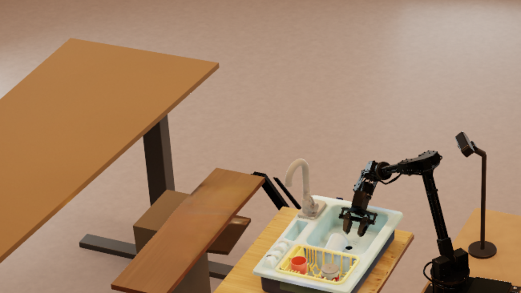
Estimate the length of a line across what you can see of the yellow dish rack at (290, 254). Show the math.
True size ≈ 18.8 cm
Edge pixels: (283, 257), (352, 271)
Size in the image = √((352 − 283)² + (271 − 257)²) = 70 px
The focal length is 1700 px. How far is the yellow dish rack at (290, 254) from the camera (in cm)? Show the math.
Distance from the camera = focal length × true size ÷ size in the image = 1700 × 18.8 ÷ 70 = 456.6 cm
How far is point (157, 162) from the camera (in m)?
5.602
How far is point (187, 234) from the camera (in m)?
4.489
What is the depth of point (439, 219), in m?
4.258
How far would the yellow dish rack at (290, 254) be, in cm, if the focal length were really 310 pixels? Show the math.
Distance from the camera = focal length × true size ÷ size in the image = 310 × 18.8 ÷ 70 = 83.3 cm
